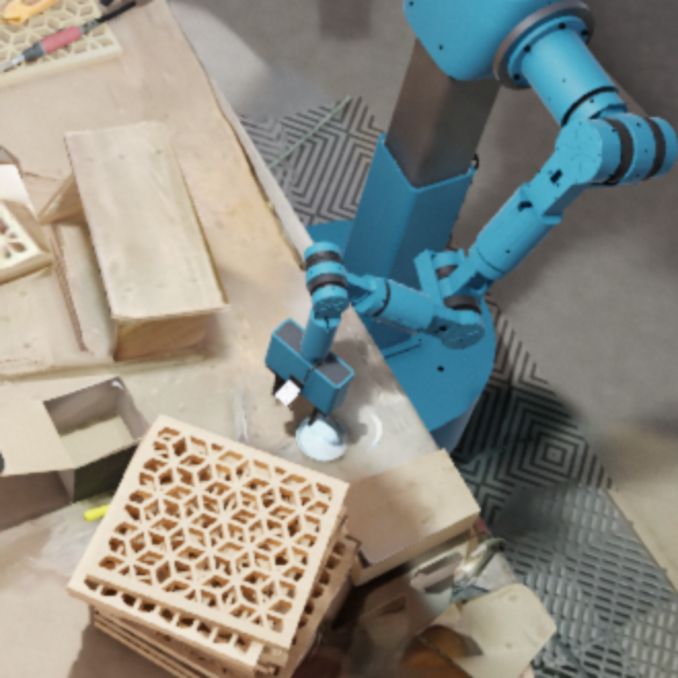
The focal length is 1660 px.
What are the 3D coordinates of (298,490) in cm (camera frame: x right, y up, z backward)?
(-5.8, -21.8, -239.5)

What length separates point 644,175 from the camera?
2521mm

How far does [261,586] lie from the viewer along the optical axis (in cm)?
229.9

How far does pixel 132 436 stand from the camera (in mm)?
2694

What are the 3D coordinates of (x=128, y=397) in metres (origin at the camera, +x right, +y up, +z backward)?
(-0.333, -0.093, -2.633)

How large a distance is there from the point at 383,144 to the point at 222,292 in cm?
55.5

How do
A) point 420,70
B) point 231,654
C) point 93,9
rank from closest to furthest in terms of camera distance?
1. point 231,654
2. point 420,70
3. point 93,9

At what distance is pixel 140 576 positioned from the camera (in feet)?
7.525

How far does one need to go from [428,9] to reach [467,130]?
29.5 cm

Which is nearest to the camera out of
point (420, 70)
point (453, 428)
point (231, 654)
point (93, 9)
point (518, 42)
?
point (231, 654)

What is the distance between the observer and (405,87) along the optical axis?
2930 millimetres

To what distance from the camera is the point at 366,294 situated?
2.563 metres

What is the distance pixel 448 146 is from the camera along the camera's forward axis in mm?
2955

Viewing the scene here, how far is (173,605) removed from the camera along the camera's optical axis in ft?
7.415

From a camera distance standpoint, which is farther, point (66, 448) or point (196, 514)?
point (66, 448)

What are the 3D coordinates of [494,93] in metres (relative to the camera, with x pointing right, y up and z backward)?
(0.267, 0.421, -2.883)

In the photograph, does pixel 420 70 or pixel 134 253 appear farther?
pixel 420 70

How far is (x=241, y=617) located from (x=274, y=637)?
5.9 cm

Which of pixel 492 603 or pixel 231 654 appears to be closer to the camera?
pixel 231 654

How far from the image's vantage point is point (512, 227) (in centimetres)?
256.8

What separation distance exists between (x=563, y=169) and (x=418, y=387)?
3.398 ft

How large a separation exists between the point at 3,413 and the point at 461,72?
912 millimetres

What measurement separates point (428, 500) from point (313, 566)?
15.08 inches
